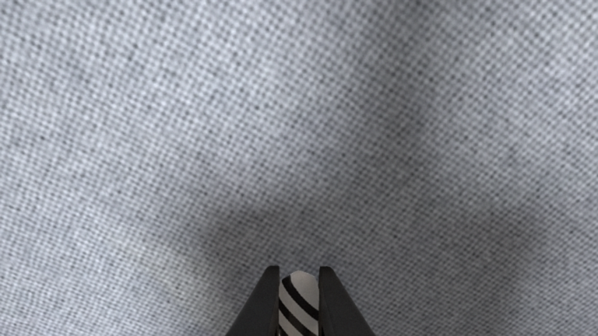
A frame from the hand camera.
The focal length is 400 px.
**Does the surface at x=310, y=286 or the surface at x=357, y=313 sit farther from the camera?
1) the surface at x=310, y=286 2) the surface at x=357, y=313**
1

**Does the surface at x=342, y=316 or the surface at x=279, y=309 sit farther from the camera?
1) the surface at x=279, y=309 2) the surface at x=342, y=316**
1

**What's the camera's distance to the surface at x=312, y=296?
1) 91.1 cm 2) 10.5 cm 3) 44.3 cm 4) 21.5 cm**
2

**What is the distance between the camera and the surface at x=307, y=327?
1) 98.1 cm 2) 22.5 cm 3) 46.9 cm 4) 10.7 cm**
4

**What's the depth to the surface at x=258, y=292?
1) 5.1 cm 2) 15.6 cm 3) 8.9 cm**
3

